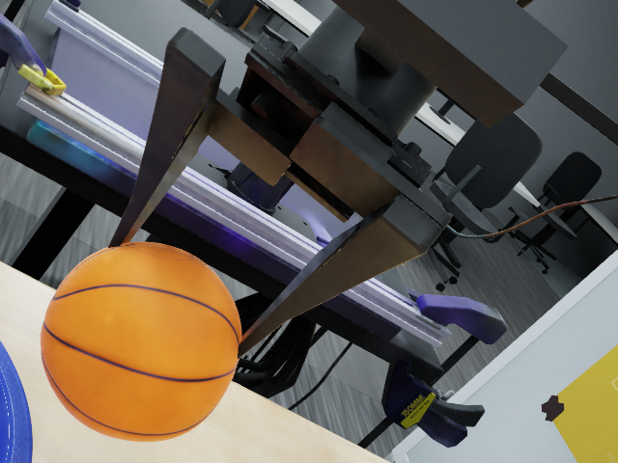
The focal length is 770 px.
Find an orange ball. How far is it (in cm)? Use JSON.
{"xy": [120, 342], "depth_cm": 30.3}
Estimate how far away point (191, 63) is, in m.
0.27
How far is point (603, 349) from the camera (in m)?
1.86
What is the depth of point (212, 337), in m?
0.32
